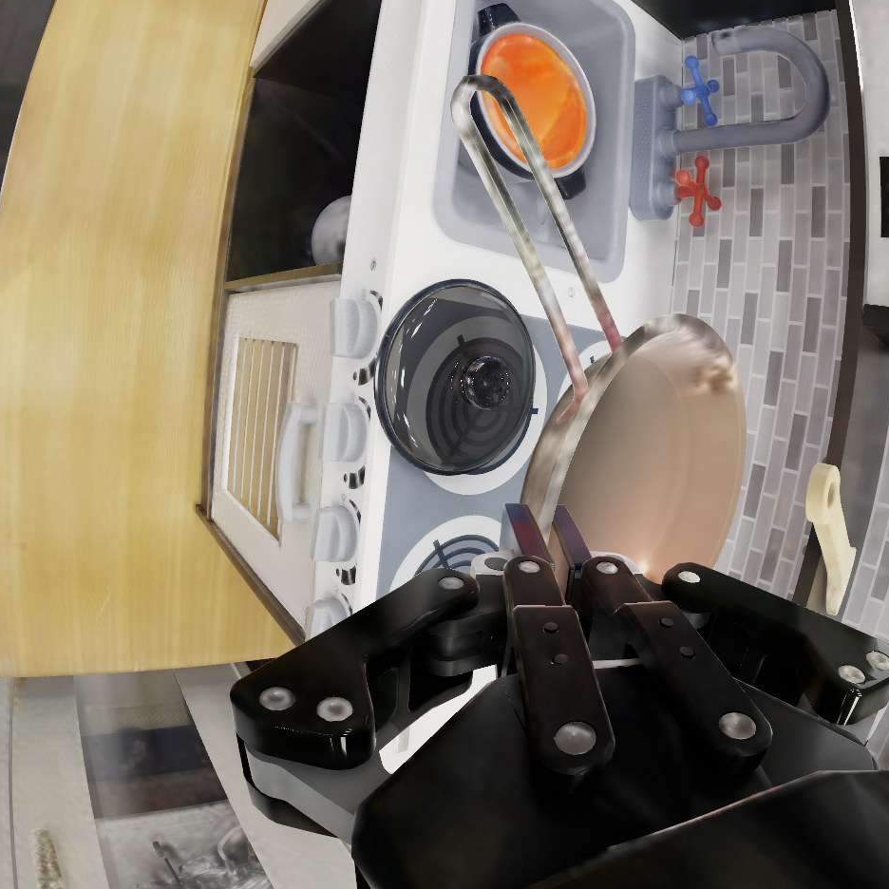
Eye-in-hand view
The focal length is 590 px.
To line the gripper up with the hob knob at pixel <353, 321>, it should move 2.9in left and 1.7in up.
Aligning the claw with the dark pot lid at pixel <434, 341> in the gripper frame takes 0.9in left and 1.4in up.
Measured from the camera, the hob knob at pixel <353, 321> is 14.8in away.
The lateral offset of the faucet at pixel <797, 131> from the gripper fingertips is 9.0in right.
